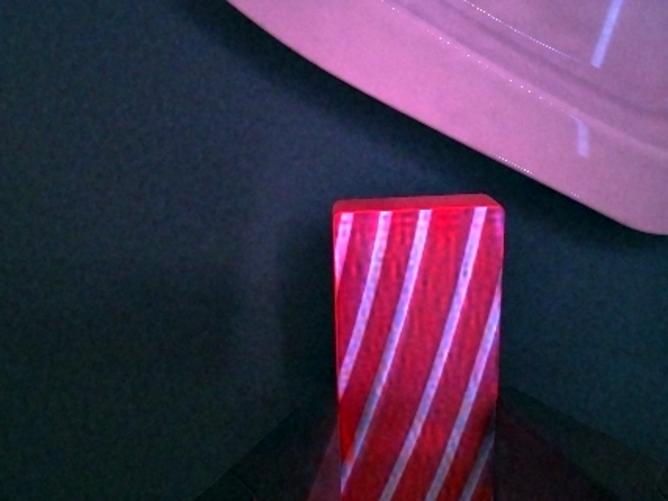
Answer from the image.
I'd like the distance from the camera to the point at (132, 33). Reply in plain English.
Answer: That's 11.0 centimeters.
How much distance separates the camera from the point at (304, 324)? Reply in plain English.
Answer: The point at (304, 324) sits about 12.3 centimeters away.
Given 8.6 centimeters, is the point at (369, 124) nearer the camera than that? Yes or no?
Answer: no
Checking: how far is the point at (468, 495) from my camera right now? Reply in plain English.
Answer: 10.5 centimeters from the camera.
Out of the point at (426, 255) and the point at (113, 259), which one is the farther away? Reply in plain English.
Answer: I think the point at (113, 259).
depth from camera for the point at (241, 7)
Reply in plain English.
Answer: The camera is 9.7 centimeters from the point at (241, 7).
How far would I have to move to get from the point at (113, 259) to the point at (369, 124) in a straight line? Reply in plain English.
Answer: About 5.4 centimeters, straight-line.
